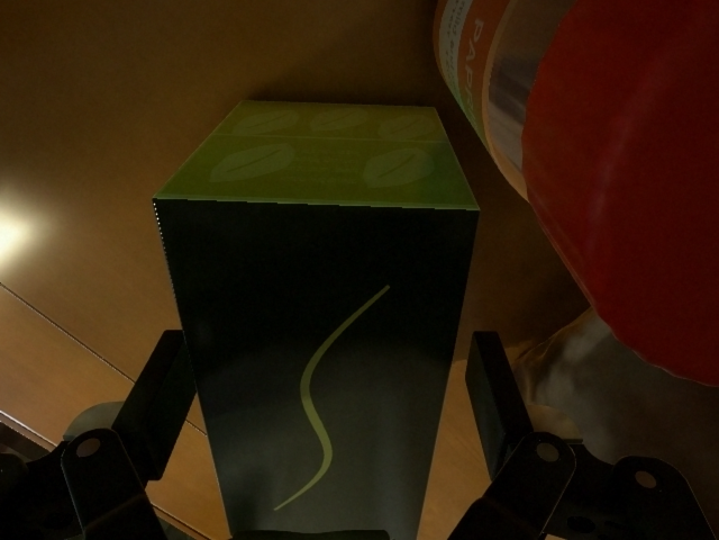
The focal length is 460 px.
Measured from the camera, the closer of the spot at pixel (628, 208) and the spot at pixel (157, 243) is the spot at pixel (628, 208).
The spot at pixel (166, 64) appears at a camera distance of 16 centimetres.
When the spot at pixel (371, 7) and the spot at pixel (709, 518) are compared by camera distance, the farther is the spot at pixel (371, 7).
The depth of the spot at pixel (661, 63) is 3 centimetres.
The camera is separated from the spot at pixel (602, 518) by 10 centimetres.
